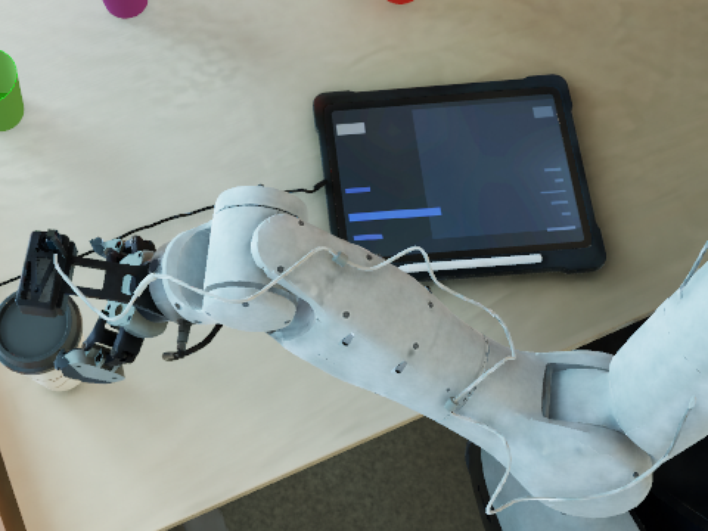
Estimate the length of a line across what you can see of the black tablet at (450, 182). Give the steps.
Real span ≈ 30.6 cm
Endpoints: (324, 192), (585, 172)
Span in the image = √((585 − 324)² + (192 − 172)²) = 262 px
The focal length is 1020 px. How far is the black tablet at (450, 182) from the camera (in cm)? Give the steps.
Distance from the camera = focal length × real span / span in the image = 1020 × 30.6 / 262 = 119.1 cm
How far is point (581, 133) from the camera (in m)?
1.226
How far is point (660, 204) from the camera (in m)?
1.188
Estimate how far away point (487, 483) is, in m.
1.554
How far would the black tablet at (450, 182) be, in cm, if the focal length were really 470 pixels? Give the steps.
Distance from the camera = focal length × real span / span in the image = 470 × 30.6 / 262 = 54.9 cm
